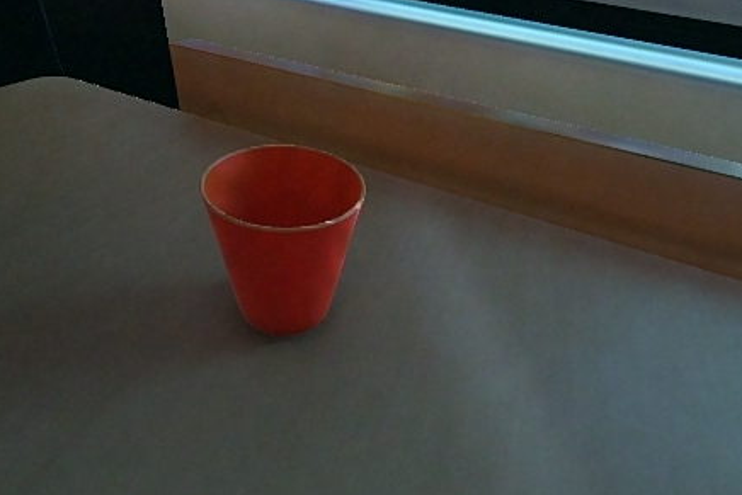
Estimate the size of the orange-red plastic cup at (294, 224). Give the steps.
Actual size ≈ 9.7 cm
Edge pixels: (267, 144), (325, 314)
Size in pixels = √((325 - 267)² + (314 - 144)²) = 180 px
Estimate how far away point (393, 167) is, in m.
0.388
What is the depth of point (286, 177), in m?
0.228
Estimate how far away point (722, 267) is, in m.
0.323
